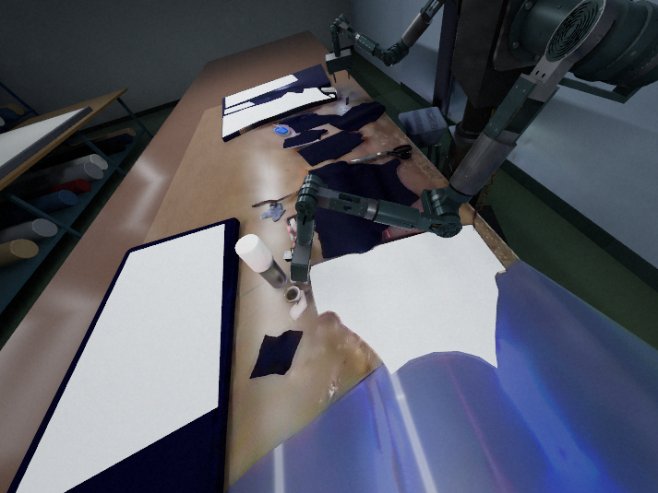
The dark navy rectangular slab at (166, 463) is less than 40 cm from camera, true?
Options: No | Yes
No
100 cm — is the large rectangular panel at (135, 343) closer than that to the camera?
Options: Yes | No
Yes
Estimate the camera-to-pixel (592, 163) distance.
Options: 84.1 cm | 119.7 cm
119.7 cm
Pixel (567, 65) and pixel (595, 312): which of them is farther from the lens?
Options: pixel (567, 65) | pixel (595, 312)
pixel (595, 312)
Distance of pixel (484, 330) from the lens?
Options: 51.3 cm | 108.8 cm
51.3 cm
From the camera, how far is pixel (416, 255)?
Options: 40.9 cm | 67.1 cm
67.1 cm
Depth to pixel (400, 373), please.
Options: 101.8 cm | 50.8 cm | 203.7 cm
50.8 cm
